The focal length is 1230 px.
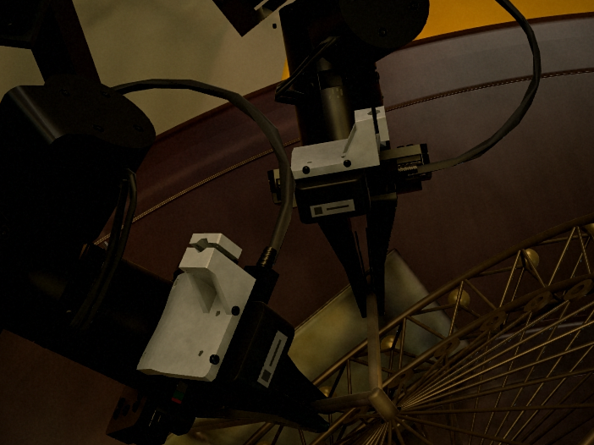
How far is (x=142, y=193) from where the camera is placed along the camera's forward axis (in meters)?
1.056

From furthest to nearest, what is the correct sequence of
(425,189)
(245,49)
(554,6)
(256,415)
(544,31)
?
(245,49) → (554,6) → (544,31) → (425,189) → (256,415)

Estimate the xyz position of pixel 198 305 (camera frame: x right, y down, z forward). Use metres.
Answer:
(-0.045, 0.038, 0.566)

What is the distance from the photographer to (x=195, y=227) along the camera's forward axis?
1.037 m

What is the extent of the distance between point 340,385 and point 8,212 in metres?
0.344

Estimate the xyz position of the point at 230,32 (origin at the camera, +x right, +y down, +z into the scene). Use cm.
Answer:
(-11.2, -32.2, 208.5)

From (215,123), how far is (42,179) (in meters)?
0.549

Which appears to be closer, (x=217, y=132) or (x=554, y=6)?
(x=217, y=132)

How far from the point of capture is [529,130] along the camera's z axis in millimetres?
1061

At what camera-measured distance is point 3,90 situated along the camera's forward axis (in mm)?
2058

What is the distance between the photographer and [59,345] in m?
0.599

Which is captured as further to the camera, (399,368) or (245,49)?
(245,49)

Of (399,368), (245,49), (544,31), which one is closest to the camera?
(399,368)

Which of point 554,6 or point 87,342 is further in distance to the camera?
point 554,6

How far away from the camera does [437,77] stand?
3.589ft

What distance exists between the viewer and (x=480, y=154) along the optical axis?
71.8cm

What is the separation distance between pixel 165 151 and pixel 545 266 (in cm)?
34.0

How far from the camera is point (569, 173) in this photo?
103.8cm

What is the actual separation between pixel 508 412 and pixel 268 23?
1.548 metres

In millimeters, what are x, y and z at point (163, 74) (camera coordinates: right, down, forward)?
(-222, -246, 2051)

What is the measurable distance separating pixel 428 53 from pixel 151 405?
605 millimetres

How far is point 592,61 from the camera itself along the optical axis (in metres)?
1.091
